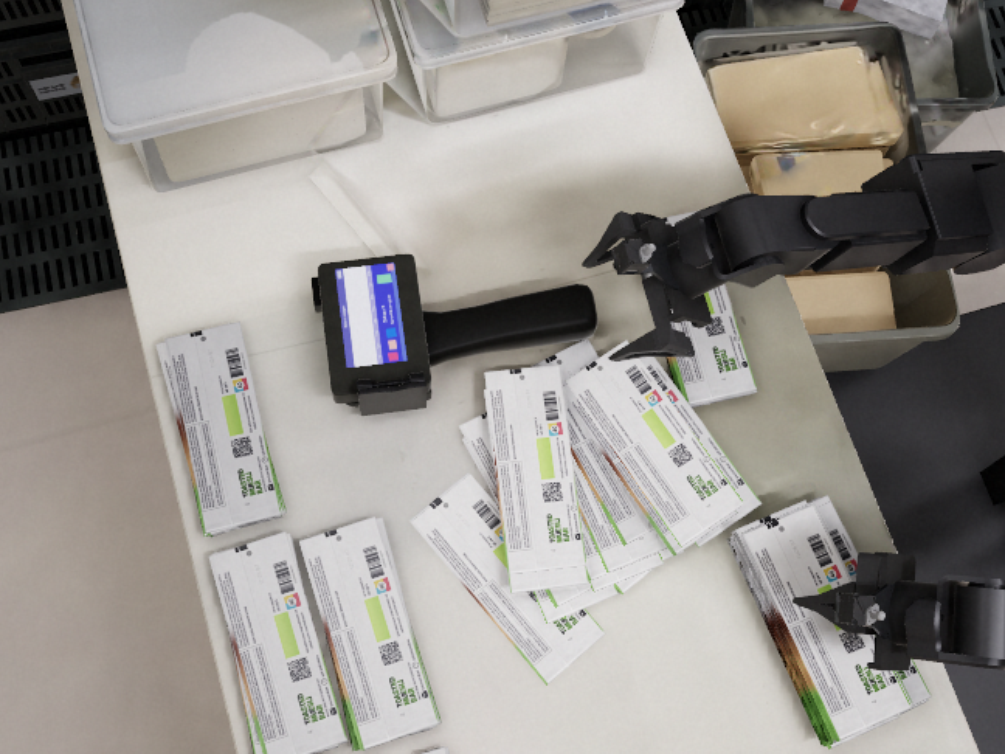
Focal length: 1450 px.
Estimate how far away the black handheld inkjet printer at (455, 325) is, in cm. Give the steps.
Real size ≈ 27.7 cm
Edges: (325, 341), (595, 308)
Apparent size = sqrt((595 - 325)^2 + (341 - 308)^2) = 272 px
Distance from the camera = focal length * real size / apparent size = 1450 * 27.7 / 272 = 147.7 cm
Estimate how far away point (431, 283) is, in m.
1.56
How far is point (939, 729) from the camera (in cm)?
142.7
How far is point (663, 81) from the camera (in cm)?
166.2
